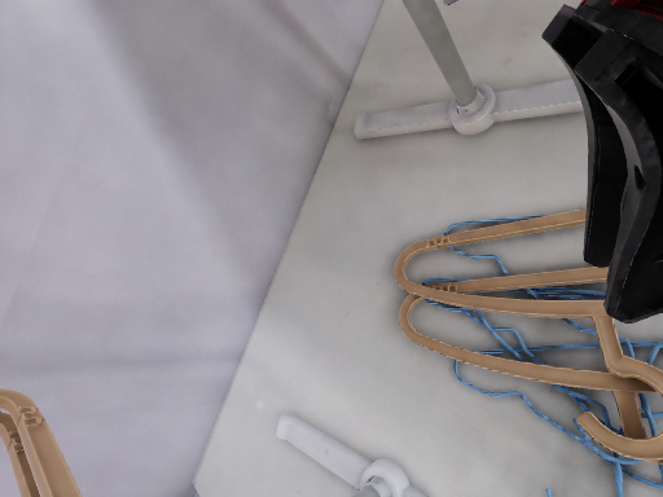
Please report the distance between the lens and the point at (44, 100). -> ~327 millimetres
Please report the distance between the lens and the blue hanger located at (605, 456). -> ~283 millimetres
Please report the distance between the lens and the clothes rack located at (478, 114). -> ~422 millimetres
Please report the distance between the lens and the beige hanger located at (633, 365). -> ~277 millimetres
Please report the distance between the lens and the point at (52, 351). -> ~403 millimetres
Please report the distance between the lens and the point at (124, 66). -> ~364 millimetres
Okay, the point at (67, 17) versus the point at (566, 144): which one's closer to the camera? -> the point at (67, 17)
